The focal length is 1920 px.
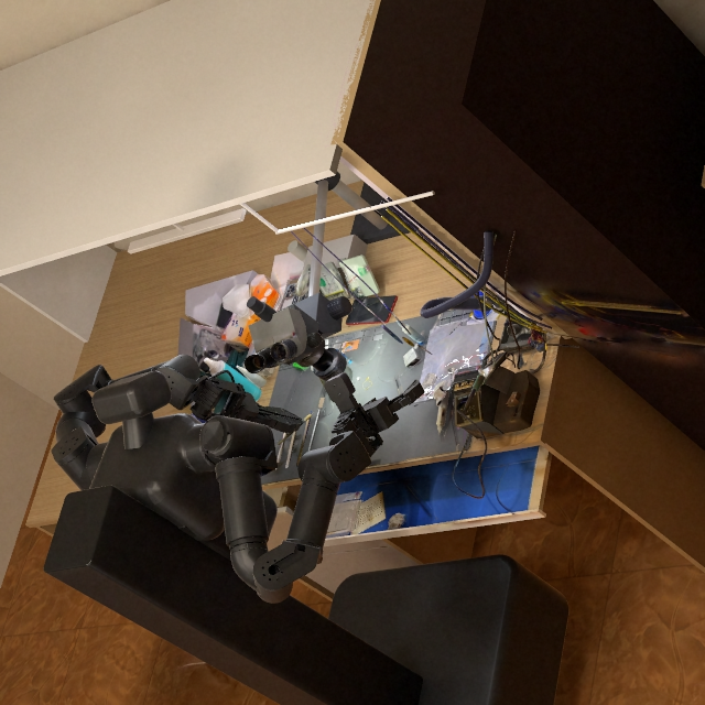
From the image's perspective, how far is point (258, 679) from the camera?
4155 mm

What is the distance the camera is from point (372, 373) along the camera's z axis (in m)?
4.520

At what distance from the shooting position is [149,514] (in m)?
3.897

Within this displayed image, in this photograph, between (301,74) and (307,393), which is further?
(307,393)

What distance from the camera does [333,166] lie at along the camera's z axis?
12.095ft

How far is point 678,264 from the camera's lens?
3.977 meters

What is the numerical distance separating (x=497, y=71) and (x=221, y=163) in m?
0.655

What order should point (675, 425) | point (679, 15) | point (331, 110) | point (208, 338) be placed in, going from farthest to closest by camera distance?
point (208, 338) > point (675, 425) > point (679, 15) > point (331, 110)

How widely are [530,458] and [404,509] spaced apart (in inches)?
13.65

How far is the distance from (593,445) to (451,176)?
2.624ft

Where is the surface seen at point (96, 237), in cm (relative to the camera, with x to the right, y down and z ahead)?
(-55.3, -24.8, 413.3)

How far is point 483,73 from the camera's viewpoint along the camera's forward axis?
140.51 inches

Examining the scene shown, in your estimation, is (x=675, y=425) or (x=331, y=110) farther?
(x=675, y=425)

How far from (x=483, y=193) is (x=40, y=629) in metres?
2.937

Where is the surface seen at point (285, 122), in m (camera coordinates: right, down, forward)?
(-0.134, -0.463, 3.863)

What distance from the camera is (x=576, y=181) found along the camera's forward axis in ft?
12.285

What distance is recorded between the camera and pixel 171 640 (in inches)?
159.53
